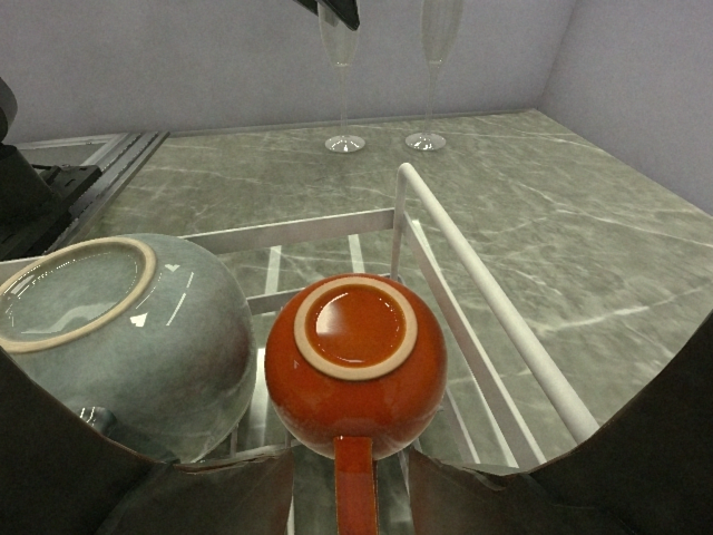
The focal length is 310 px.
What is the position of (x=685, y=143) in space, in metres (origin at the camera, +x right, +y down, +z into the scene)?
(0.391, -0.148, 0.363)

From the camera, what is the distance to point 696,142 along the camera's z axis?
35.2 centimetres

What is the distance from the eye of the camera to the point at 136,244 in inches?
4.76

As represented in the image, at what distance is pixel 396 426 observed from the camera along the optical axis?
0.11m

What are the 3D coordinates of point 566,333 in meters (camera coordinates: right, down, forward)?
(0.164, 0.052, 0.240)

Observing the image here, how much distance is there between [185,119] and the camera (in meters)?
0.57

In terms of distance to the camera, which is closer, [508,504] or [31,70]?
[508,504]

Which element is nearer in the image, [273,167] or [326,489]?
[326,489]

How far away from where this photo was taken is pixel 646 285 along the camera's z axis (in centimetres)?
27.2

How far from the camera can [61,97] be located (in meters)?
0.52

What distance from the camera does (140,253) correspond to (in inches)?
4.65

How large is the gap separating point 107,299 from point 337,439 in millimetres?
93

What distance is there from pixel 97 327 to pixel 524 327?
122mm

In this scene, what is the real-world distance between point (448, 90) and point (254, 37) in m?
0.35

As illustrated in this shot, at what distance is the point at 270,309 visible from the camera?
0.21m

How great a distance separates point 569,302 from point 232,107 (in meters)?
0.60

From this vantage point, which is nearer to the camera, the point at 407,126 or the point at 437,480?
the point at 437,480
